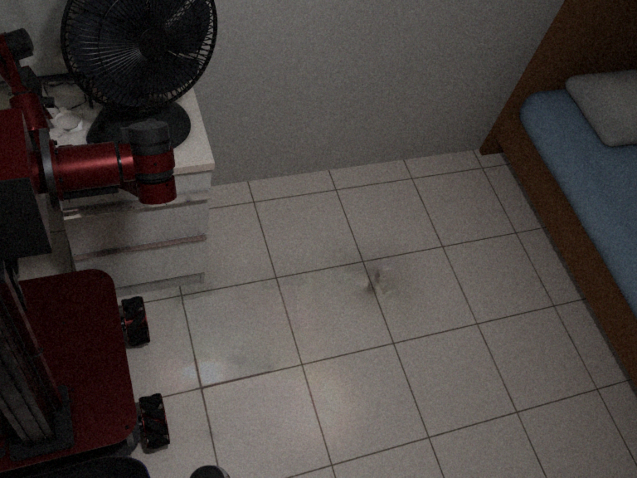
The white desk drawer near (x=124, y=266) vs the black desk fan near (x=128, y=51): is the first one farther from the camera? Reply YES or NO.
YES
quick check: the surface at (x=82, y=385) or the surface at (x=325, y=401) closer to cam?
the surface at (x=82, y=385)
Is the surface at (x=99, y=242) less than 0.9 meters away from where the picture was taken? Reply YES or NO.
NO
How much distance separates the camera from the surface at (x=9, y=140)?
approximately 1.29 meters
